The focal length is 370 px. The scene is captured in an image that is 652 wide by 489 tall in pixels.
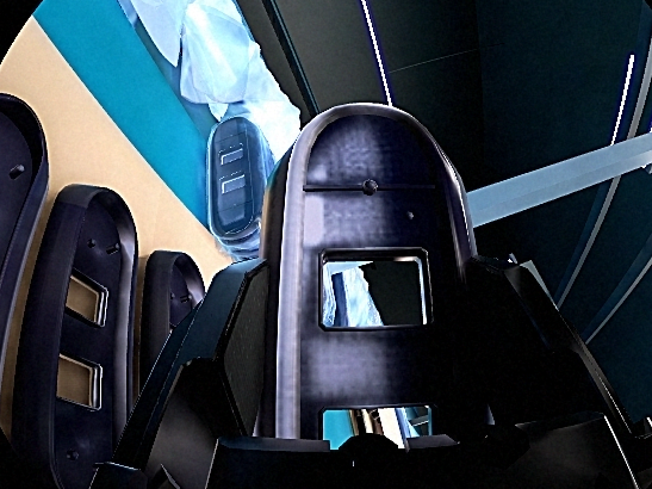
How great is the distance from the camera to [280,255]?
0.093m

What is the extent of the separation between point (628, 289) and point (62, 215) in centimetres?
155.0

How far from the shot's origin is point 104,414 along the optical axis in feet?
0.419

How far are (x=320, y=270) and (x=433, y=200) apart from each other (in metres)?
0.036

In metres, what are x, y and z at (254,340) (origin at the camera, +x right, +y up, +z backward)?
(-0.015, -0.021, -0.078)

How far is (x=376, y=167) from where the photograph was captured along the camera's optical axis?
102mm

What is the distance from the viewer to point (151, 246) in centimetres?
21.8

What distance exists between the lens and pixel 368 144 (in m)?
0.106

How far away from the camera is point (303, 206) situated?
9.8 cm

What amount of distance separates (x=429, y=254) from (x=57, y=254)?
135 millimetres

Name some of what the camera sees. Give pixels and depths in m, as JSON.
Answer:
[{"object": "crumpled bag", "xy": [260, 90], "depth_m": 0.542}]

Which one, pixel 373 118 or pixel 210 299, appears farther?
pixel 373 118

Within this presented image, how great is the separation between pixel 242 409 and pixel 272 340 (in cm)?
2.2

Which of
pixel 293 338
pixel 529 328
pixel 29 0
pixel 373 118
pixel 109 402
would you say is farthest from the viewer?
pixel 109 402

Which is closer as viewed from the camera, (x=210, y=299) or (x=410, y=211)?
(x=210, y=299)

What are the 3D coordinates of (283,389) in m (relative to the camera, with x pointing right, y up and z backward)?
(-0.010, -0.032, -0.079)

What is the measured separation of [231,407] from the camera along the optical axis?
0.205ft

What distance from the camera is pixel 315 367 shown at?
8.2cm
